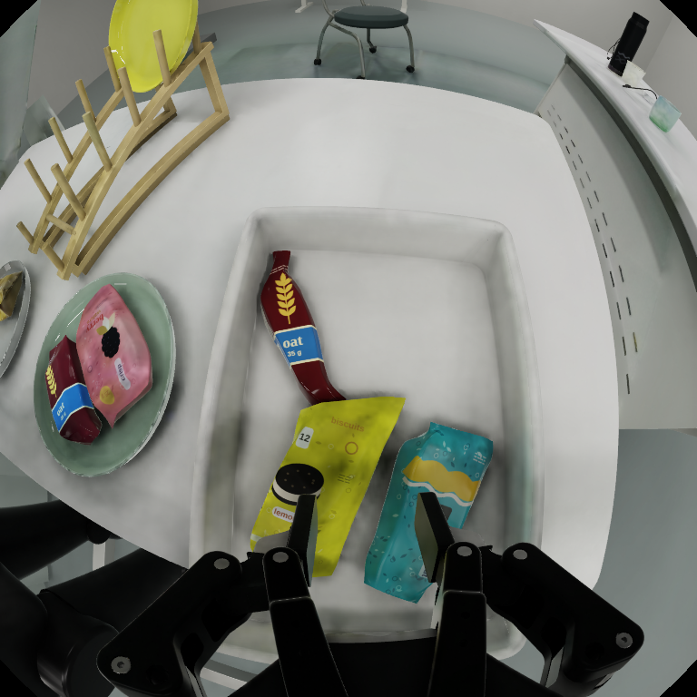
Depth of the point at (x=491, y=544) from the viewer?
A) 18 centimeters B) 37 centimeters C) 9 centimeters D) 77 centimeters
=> A
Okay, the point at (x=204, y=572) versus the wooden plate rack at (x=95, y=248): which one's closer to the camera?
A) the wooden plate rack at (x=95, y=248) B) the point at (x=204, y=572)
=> B
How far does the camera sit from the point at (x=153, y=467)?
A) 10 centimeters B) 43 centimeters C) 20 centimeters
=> C
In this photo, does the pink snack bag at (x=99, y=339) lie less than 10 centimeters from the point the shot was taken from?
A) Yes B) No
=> B
